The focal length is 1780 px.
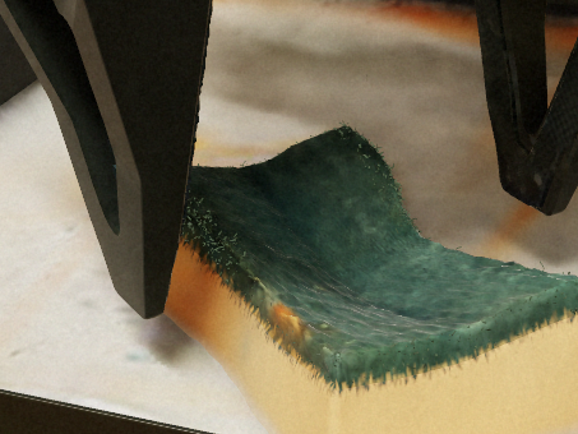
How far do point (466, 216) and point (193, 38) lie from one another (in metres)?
0.13

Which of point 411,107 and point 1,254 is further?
point 411,107

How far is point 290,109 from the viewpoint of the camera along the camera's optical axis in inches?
16.51

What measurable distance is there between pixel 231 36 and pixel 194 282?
0.515ft

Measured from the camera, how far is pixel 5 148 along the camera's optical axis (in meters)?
0.40

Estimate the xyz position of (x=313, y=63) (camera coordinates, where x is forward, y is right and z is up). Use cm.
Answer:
(45.1, 0.6, 3.9)

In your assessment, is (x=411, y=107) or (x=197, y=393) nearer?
(x=197, y=393)

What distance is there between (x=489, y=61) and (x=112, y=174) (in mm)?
83

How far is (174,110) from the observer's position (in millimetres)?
265

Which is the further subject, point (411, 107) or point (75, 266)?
point (411, 107)

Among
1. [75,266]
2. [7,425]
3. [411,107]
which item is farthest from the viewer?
[411,107]

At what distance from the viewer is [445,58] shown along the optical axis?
454mm

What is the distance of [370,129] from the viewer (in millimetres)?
403

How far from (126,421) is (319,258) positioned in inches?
3.62

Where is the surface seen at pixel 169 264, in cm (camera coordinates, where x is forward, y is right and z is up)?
(29.0, -2.0, -0.8)

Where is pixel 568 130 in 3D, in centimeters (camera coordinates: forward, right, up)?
(32.2, 5.0, 1.6)

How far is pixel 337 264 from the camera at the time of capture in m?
0.33

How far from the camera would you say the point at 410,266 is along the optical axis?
0.32 m

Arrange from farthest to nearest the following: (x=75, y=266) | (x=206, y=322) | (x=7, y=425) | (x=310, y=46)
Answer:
(x=310, y=46), (x=75, y=266), (x=206, y=322), (x=7, y=425)

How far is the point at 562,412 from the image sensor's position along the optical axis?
29.4 centimetres

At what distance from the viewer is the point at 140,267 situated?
289 millimetres

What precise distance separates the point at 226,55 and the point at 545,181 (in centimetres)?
14.5

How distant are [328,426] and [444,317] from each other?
32mm
